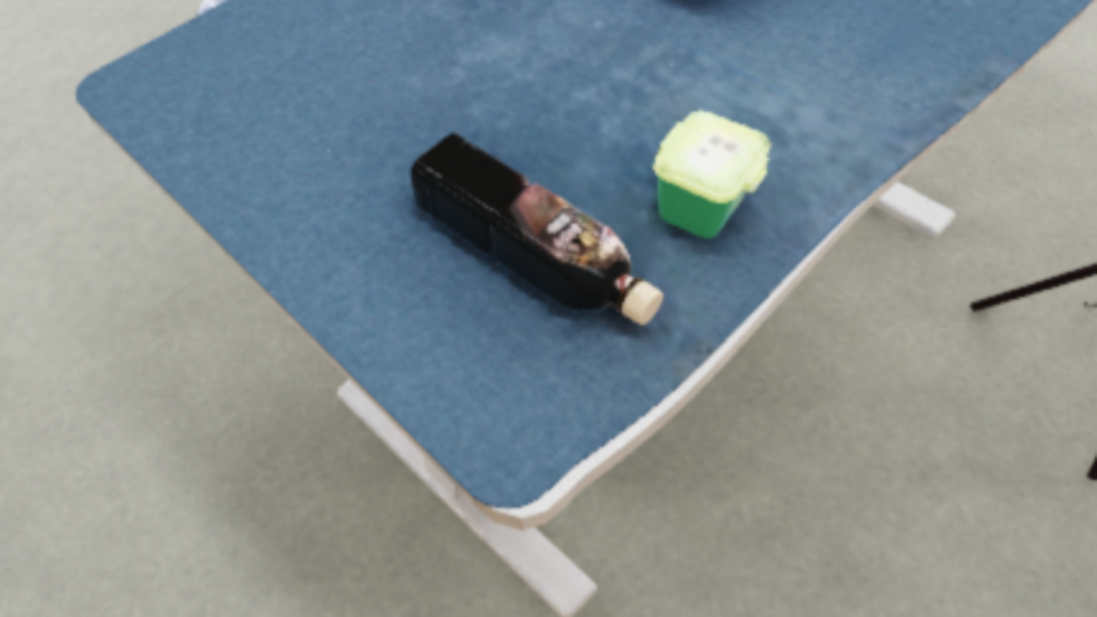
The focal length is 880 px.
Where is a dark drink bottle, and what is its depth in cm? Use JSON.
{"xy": [559, 239], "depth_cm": 72.7}
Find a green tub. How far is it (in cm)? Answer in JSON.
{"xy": [704, 201], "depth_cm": 75.0}
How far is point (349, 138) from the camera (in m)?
0.91
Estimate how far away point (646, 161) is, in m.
0.86
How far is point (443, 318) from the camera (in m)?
0.76
